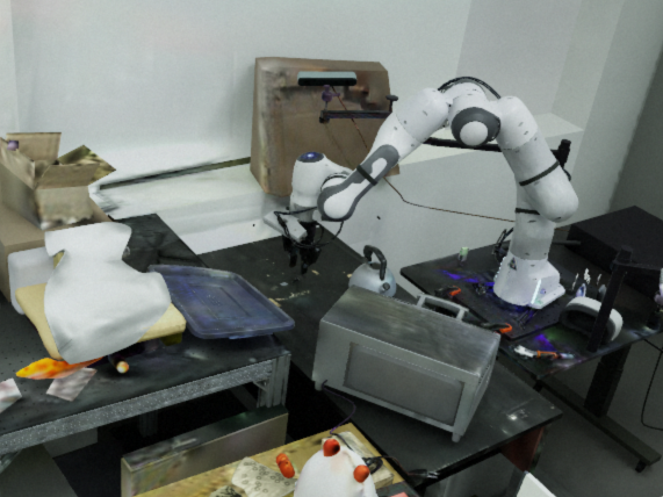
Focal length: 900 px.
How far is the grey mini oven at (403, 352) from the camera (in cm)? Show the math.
Physical span ≈ 42.9 cm
Edge pixels: (319, 321), (488, 385)
Span in pixels = √((488 − 319)² + (385 − 321)²) = 181 px
Distance = focal length × physical span / span in pixels = 900 × 42.9 / 181 = 213.3 cm
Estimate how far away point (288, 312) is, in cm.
245.0
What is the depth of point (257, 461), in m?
1.919
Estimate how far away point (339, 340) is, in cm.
207.4
